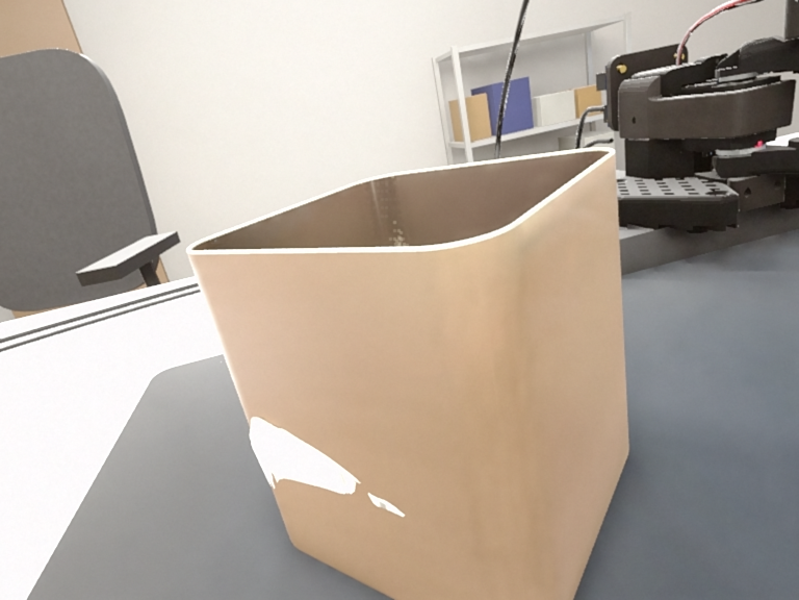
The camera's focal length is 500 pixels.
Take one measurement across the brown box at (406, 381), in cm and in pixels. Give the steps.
Actual span ≈ 8.9 cm
Endpoints: (236, 390), (625, 371)
Span in the image = √((625 - 236)² + (390 - 371)²) = 389 px
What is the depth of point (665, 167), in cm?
27.2
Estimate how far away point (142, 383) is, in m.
0.25
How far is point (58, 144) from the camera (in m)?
1.12
